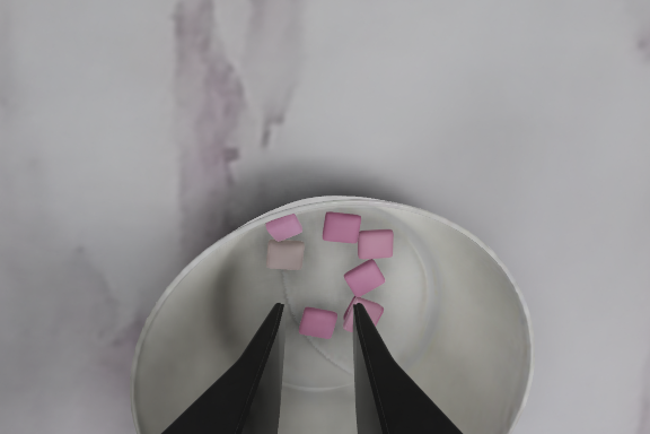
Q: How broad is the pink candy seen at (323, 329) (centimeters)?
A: 1.4 cm.
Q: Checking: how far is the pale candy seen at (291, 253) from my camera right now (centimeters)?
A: 14.6 cm.
